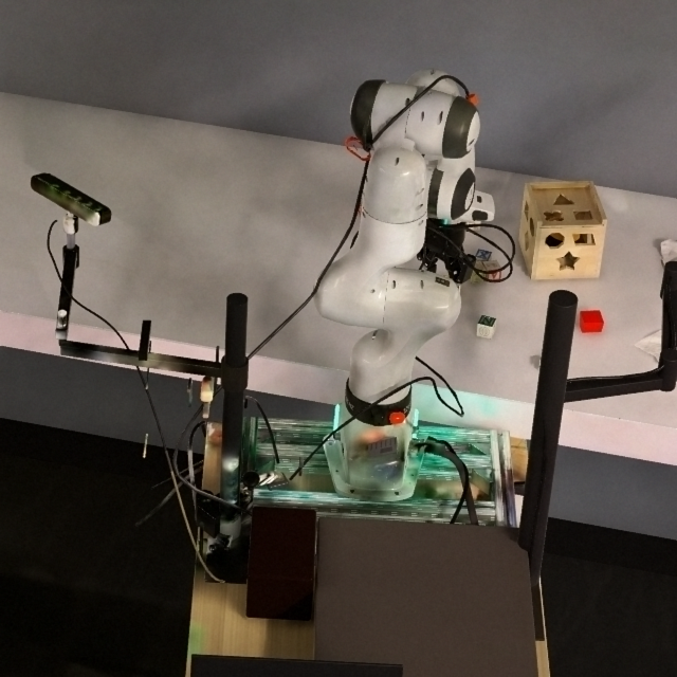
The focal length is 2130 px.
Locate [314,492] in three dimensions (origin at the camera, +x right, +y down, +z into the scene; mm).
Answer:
(-43, 275, 3814)

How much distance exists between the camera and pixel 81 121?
4.676 metres

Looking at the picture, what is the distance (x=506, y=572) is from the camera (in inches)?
141.71

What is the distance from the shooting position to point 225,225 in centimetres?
438.4

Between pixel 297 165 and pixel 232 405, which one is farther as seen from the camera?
pixel 297 165

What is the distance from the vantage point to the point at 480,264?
426.0 centimetres

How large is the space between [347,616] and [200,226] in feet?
3.789

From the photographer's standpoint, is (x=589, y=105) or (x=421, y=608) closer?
(x=421, y=608)

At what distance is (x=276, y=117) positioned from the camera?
463.7 centimetres

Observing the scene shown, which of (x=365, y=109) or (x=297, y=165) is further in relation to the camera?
(x=297, y=165)

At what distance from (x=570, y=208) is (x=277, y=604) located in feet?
3.711

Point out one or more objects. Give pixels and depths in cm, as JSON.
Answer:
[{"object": "wooden shape sorter cube", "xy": [579, 216], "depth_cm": 435.8}, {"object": "red block", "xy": [597, 324], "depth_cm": 412.7}, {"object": "dark rectangular box", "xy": [291, 589], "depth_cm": 354.9}]

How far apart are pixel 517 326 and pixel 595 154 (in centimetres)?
54.7

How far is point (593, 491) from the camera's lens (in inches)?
199.56

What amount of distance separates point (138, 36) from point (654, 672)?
185.1 cm

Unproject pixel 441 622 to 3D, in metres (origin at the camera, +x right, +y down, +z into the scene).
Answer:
(0.169, 0.465, 3.496)

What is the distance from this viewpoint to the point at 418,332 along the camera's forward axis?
3.676 m

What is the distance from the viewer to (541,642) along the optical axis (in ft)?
11.803
